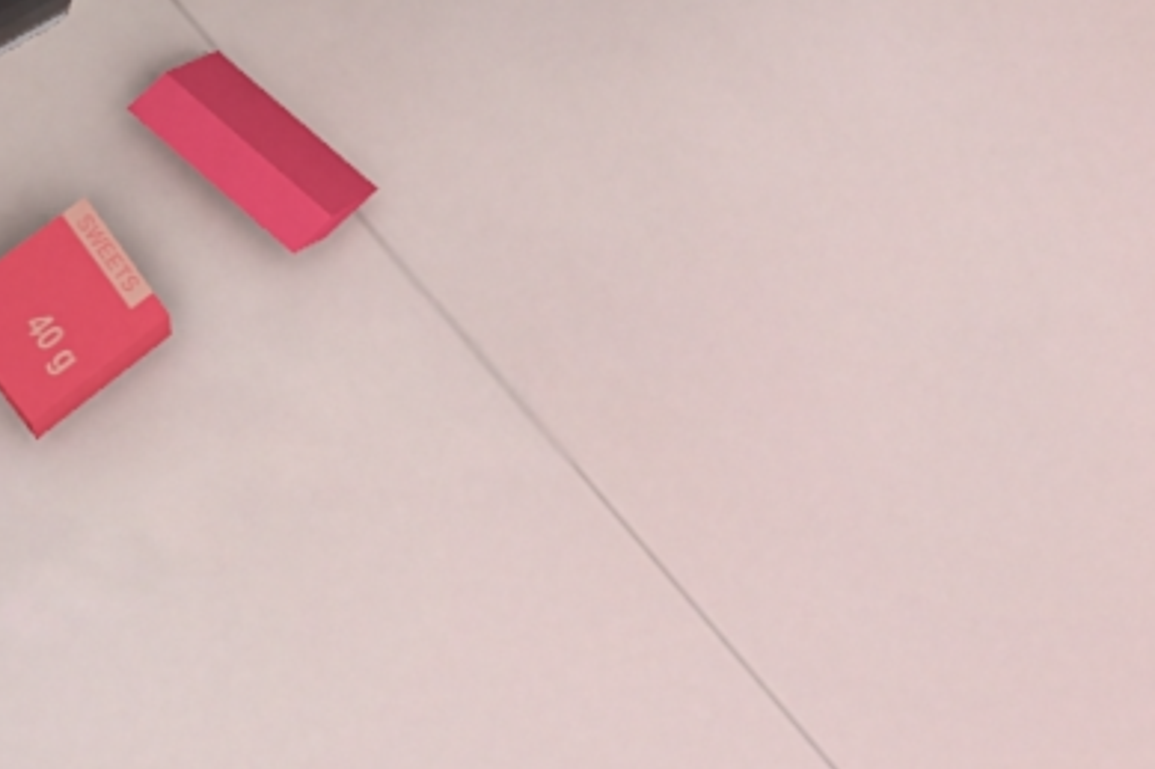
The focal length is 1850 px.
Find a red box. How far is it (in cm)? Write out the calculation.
Location: (81, 328)
Opposite edges: (10, 252), (108, 382)
Apparent size = √((108 - 10)² + (382 - 252)²) = 163 px
Physical size ≈ 5.7 cm
Depth = focal length · physical size / apparent size = 1850 · 5.7 / 163 = 64.7 cm
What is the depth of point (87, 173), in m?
0.69
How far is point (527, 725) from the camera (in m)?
0.65
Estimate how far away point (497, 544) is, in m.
0.67
